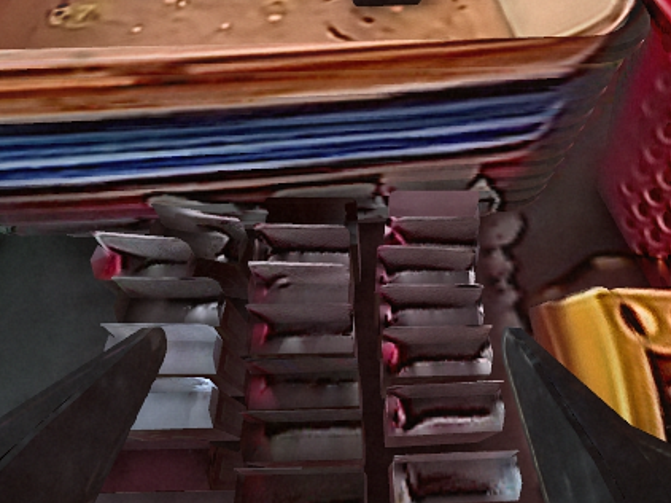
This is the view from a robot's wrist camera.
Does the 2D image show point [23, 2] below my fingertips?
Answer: no
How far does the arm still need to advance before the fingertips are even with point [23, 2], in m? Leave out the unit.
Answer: 0.265
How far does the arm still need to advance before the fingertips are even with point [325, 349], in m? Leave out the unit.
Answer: 0.128
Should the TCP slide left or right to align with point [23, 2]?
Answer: left
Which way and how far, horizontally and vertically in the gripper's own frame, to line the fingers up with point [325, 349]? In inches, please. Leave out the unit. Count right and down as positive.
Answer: -0.9, 4.5
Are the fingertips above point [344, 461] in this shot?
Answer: yes
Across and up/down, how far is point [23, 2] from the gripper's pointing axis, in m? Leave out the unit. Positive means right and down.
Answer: -0.241, -0.075
